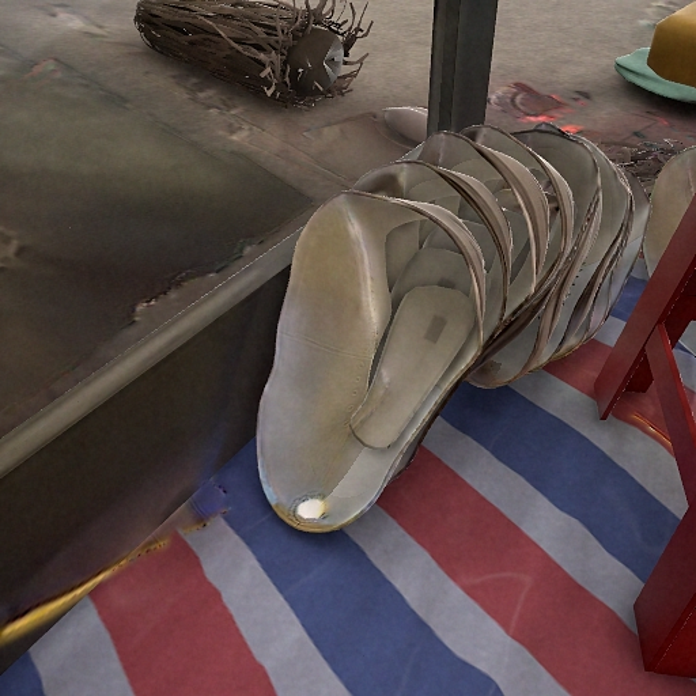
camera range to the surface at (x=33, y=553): 412 mm
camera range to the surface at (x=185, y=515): 527 mm
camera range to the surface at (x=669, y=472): 552 mm
